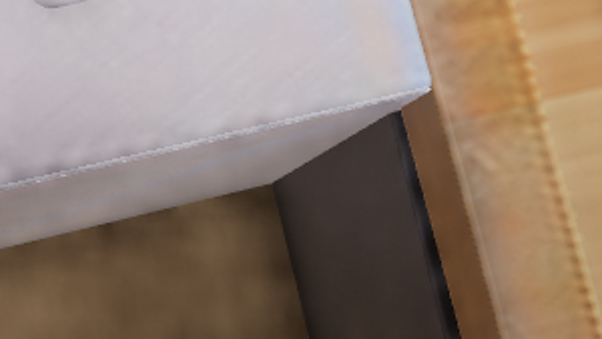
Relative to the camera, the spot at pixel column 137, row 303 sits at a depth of 7.0 inches.
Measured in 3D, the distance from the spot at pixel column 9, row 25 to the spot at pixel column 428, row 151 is 1.7 inches.
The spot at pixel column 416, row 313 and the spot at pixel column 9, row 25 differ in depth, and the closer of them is the spot at pixel column 9, row 25.
